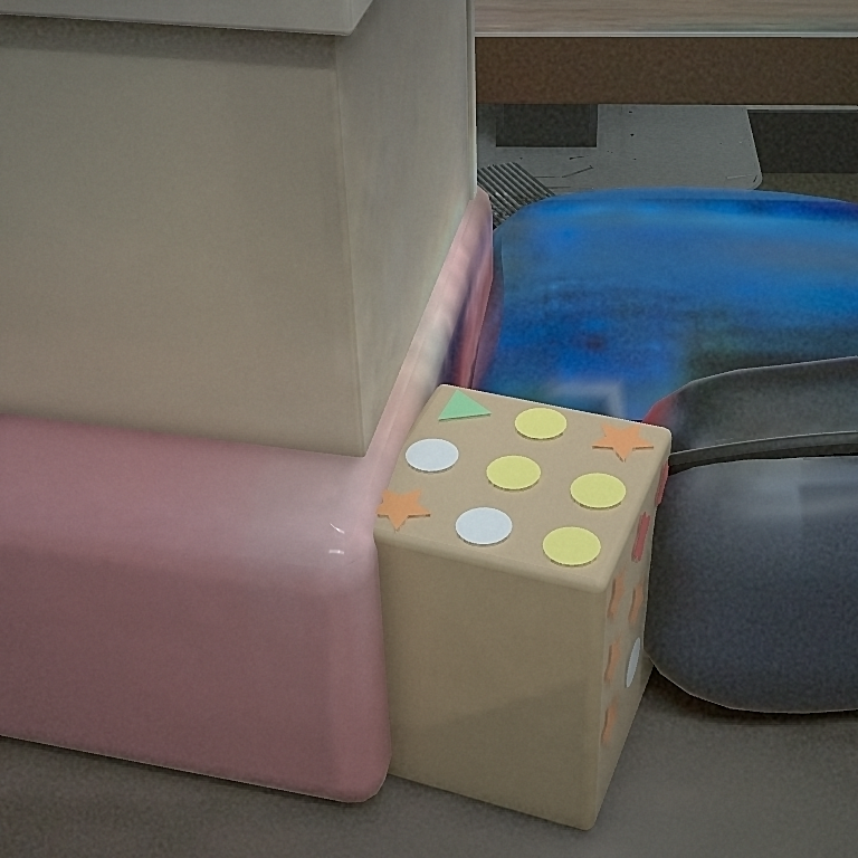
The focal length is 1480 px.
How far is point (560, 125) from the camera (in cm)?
177.7
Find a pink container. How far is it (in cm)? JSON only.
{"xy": [154, 661], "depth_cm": 31.7}
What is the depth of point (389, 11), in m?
0.293
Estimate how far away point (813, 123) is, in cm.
221.1
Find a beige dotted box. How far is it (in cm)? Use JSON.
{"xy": [524, 506], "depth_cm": 30.2}
